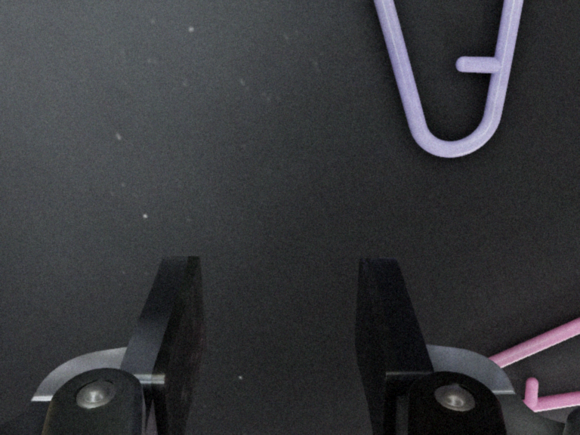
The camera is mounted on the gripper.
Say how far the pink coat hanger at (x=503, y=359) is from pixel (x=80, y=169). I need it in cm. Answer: roughly 21.7 cm
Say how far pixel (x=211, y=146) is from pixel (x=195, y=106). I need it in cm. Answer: roughly 1.8 cm
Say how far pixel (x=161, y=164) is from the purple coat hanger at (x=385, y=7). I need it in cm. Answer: roughly 10.9 cm
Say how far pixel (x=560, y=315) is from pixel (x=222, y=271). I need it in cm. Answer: roughly 16.6 cm
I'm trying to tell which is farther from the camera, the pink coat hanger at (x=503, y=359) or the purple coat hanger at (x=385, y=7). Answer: the pink coat hanger
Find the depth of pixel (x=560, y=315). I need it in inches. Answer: roughly 11.0 in
